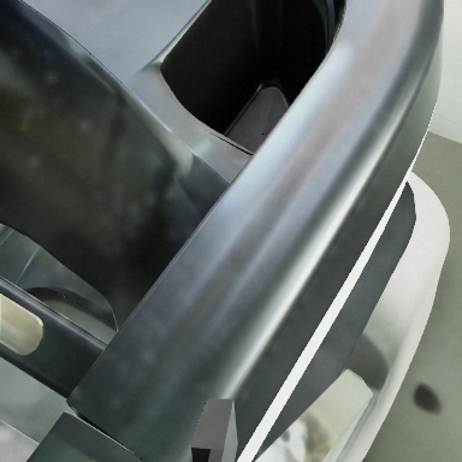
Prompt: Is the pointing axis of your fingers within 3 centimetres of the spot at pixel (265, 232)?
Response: nope

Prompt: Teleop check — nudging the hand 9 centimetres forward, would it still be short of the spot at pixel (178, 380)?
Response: yep

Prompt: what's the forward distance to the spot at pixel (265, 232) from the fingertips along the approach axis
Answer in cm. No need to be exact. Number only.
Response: 22

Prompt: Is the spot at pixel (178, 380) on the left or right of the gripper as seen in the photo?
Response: left

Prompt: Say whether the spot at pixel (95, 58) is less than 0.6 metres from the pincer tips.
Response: yep

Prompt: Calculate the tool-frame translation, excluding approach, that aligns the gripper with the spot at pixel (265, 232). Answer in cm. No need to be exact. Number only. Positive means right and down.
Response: -5, 4

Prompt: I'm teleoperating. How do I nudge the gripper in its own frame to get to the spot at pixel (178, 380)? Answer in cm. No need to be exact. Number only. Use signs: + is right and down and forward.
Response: -9, 9, 15

